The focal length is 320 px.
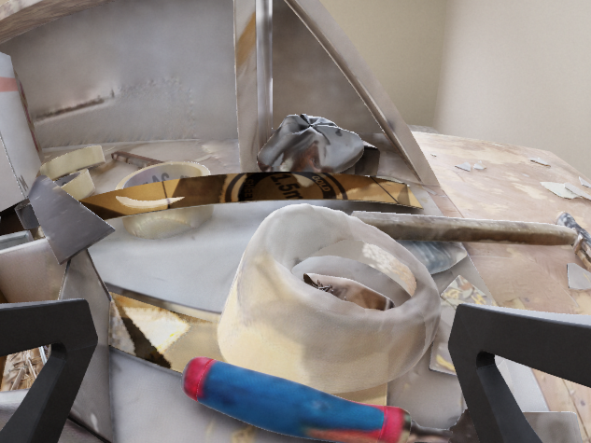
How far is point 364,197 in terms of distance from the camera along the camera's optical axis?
1.017 feet

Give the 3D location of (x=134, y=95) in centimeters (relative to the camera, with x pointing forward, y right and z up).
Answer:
(49.2, -28.8, 22.7)

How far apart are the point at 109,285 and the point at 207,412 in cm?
14.2

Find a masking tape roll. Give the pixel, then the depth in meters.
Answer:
(93, 154), 0.372 meters

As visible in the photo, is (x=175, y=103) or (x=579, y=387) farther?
(x=175, y=103)

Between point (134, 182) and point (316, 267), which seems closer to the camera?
point (316, 267)

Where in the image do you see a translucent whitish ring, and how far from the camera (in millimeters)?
(345, 343), 149 millimeters

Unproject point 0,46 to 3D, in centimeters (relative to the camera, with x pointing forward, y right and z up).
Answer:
(41.4, -65.9, 39.5)

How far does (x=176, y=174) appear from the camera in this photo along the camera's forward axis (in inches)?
13.75

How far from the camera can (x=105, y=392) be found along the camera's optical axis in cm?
14.4

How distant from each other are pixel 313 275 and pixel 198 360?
0.345ft

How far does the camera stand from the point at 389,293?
23.4 centimetres

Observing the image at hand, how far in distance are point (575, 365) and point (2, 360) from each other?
11.00 inches

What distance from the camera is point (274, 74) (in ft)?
1.701

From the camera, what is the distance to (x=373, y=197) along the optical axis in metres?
0.314

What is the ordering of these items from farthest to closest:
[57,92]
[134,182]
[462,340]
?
[57,92] > [134,182] > [462,340]

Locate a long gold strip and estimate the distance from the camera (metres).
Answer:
[244, 192], 0.287 metres

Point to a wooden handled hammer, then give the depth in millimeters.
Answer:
(527, 231), 259 millimeters

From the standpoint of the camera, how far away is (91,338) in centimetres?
7.3

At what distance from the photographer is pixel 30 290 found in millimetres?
175

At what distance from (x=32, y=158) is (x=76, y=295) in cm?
31.6
